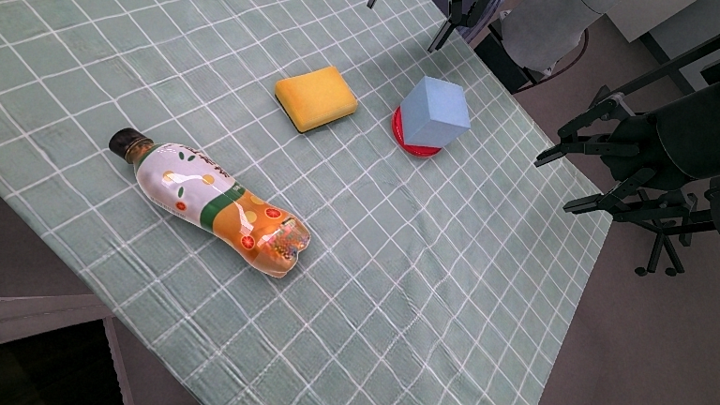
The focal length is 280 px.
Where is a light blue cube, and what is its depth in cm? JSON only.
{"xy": [427, 104], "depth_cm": 37.5}
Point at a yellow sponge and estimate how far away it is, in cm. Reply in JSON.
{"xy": [310, 101], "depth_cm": 36.5}
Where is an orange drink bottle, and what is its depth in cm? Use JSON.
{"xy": [205, 202], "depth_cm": 25.9}
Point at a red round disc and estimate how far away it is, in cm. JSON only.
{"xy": [421, 154], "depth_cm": 43.6}
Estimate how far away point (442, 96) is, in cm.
38.9
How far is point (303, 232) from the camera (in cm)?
28.8
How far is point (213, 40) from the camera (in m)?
0.369
